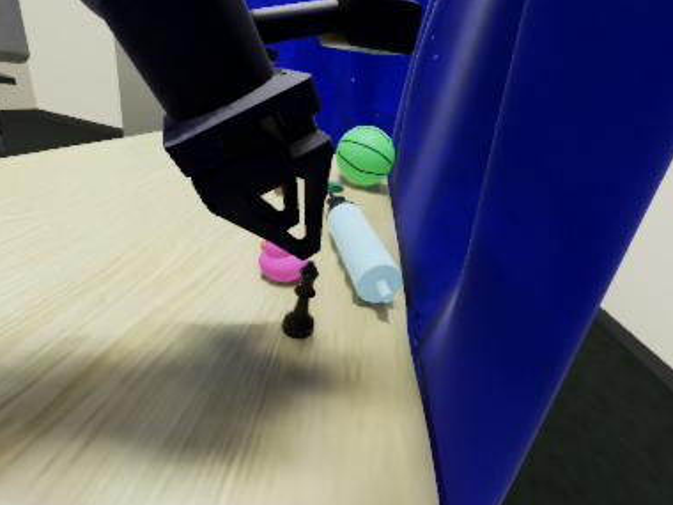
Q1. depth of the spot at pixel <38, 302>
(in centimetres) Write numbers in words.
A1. twenty-three centimetres

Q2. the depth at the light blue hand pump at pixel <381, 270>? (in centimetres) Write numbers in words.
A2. thirty centimetres

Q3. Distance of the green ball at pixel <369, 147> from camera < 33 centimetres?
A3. nope

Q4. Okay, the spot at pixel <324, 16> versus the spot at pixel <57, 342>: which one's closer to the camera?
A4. the spot at pixel <324, 16>

